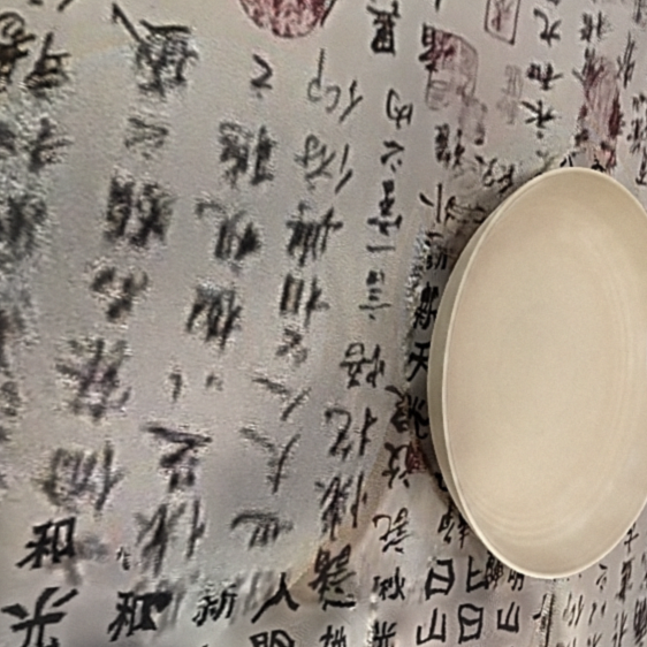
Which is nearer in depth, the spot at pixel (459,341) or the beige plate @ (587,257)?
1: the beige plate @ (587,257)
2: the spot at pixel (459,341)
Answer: 2
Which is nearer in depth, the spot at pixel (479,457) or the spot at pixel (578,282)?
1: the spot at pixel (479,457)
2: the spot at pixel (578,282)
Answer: 1
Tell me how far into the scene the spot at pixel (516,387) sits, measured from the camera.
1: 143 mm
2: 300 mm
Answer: 2
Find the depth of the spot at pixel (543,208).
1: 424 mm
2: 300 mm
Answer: 2
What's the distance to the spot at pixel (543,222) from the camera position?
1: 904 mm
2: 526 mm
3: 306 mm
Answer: 3
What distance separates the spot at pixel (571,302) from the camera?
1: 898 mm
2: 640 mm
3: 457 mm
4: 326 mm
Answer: 4
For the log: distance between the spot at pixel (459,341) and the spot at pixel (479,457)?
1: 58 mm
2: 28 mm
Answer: 1
